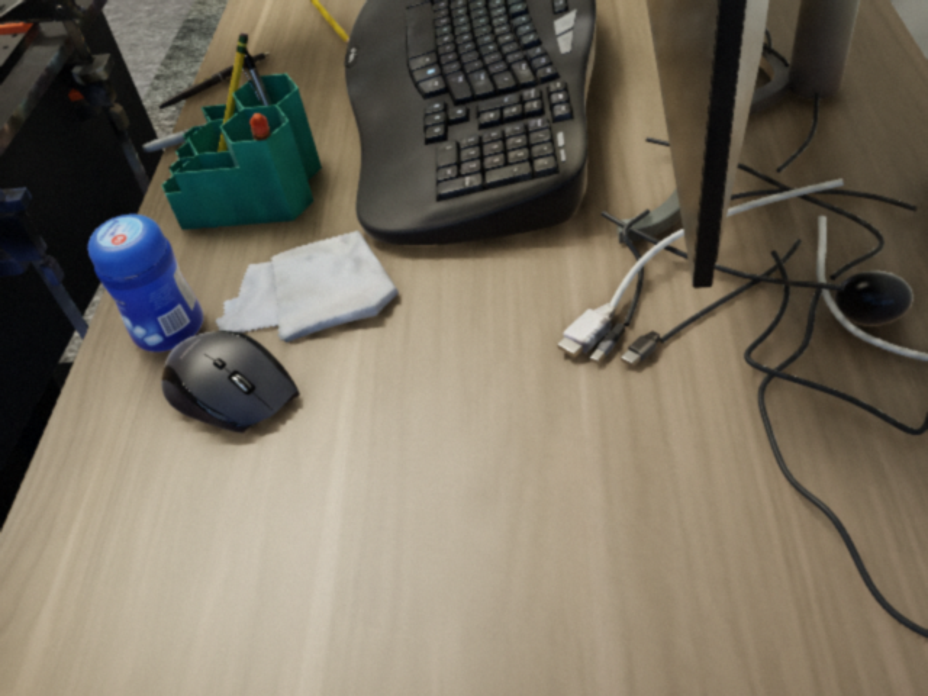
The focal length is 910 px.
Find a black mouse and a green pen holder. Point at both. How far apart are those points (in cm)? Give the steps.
Black mouse: pixel (228, 384), depth ~ 64.0 cm
Green pen holder: pixel (284, 160), depth ~ 77.7 cm
Gap in the image plane ~ 18.6 cm
Depth gap = 77.7 - 64.0 = 13.7 cm
Distance = sqrt(gap in the image plane**2 + depth gap**2) = sqrt(18.6**2 + 13.7**2) = 23.1 cm
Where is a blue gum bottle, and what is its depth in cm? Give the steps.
Position in the image: (144, 313)
Edge pixels: (120, 314), (186, 282)
Size in pixels = sqrt((186 - 120)**2 + (314 - 282)**2) = 73 px
Physical size ~ 5.4 cm
Distance from the camera = focal length * physical size / size in pixels = 910 * 5.4 / 73 = 67.3 cm
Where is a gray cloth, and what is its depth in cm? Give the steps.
Position in the image: (296, 280)
Edge pixels: (223, 315), (382, 267)
Size in pixels = sqrt((382 - 223)**2 + (315 - 267)**2) = 166 px
Physical size ~ 13.4 cm
Distance from the camera = focal length * physical size / size in pixels = 910 * 13.4 / 166 = 73.5 cm
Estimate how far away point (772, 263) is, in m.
0.699
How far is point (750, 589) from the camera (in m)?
0.521
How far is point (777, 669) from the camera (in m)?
0.488
